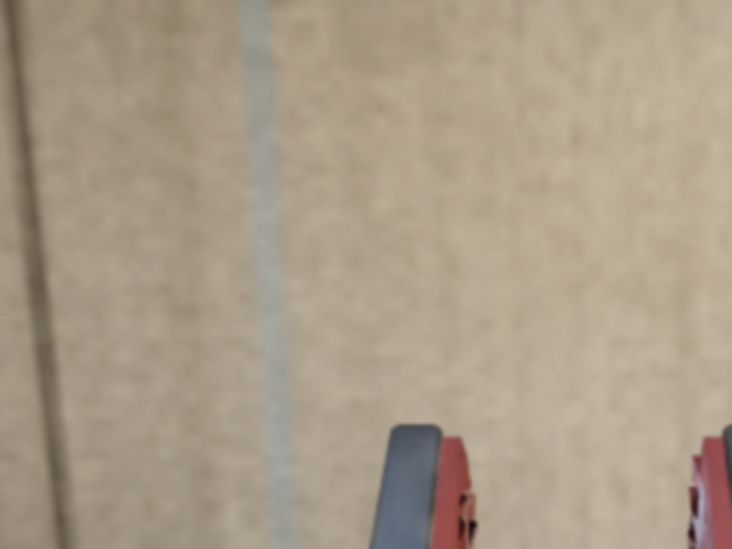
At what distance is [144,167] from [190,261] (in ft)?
0.19

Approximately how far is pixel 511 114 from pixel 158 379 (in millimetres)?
260

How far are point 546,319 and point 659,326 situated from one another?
0.218 ft

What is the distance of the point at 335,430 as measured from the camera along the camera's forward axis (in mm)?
725

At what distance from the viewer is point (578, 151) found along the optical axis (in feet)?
2.21

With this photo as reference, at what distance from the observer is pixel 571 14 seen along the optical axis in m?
0.66

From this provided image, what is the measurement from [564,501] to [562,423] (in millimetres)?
50

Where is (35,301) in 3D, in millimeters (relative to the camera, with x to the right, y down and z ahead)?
(-187, 16, 736)

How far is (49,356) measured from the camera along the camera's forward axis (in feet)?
2.43

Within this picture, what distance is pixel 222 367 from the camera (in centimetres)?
72.8

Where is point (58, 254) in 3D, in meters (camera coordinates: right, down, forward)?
(-0.173, -0.011, 0.729)

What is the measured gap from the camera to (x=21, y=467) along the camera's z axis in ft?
2.49

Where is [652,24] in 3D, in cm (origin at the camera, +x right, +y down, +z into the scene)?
(15.8, -14.0, 65.3)

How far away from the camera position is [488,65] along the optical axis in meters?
0.67

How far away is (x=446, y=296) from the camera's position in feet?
2.30

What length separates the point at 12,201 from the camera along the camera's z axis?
2.383 ft

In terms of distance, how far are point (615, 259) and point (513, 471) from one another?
5.62 inches

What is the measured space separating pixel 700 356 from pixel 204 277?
0.960 feet
